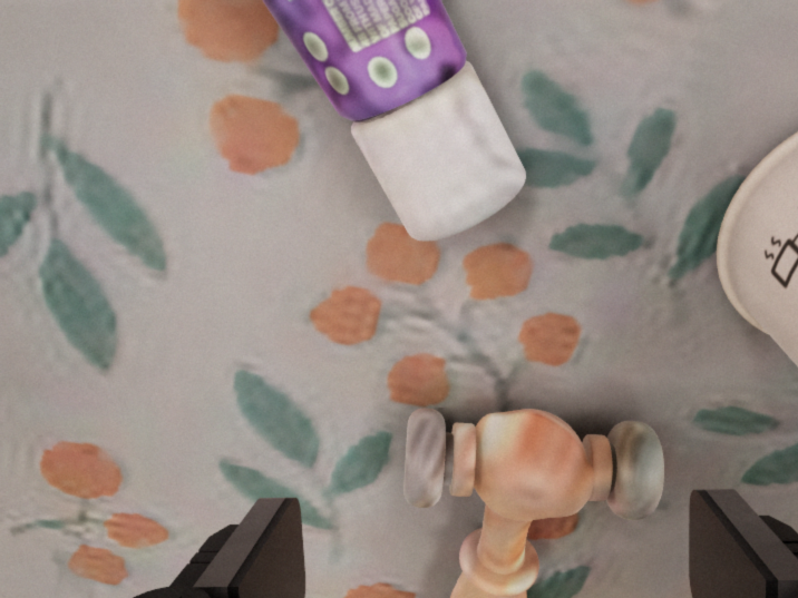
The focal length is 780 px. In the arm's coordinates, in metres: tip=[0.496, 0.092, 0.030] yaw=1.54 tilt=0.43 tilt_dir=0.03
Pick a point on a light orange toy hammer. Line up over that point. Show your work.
Light orange toy hammer: at (516, 460)
Spot straight below the gripper: (472, 280)
Offset right in the image ≈ 0.010 m
Offset up in the image ≈ -0.044 m
Image right, in the arm's axes = (cos(yaw), sin(yaw)) = (cos(1.54), sin(1.54)) = (0.031, 1.000)
Image up, in the arm's axes = (-sin(yaw), cos(yaw)) = (-1.000, 0.031)
Move = offset right × image right + offset up × image up = 0.010 × (0.031, 1.000) + (-0.044) × (-1.000, 0.031) = (0.044, 0.009) m
Goal = tip + move = (0.496, 0.092) + (0.044, 0.009) = (0.540, 0.101) m
Length of the move = √(0.044² + 0.009²) = 0.045 m
Lined up before the move (within 0.02 m)? 0.045 ≥ 0.02, so no
